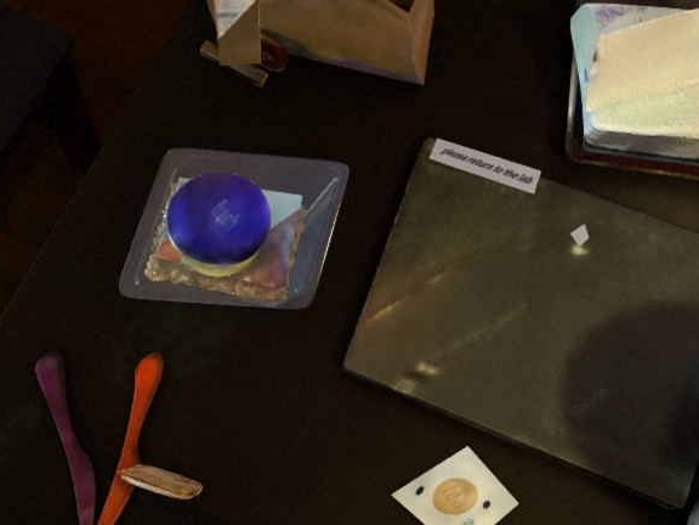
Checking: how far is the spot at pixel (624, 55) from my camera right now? 100.3 cm.
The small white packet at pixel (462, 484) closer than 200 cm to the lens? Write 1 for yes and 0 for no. 1
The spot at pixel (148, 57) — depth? 188.2 cm.
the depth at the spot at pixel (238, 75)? 107.1 cm.
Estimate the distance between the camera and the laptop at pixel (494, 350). 99.6 cm.
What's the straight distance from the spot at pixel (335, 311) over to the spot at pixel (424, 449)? 16.8 cm.
